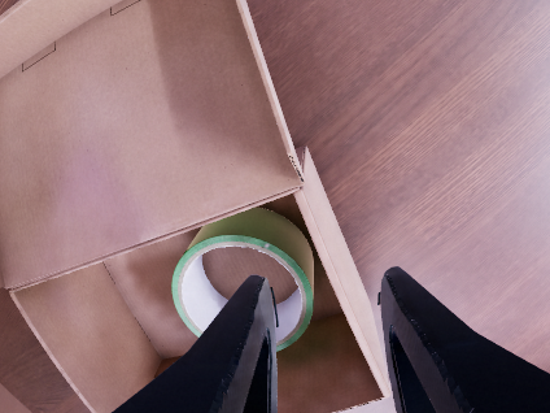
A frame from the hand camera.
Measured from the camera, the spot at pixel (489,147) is 0.250 metres away.
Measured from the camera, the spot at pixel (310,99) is 0.253 metres away.
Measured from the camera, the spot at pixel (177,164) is 0.183 metres away.
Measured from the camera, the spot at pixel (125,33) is 0.195 metres away.
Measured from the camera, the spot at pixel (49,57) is 0.209 metres away.
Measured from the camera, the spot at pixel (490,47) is 0.227 metres away.
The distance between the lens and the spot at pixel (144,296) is 0.315 metres.
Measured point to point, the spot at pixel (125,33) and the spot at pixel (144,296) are 0.204 metres apart.
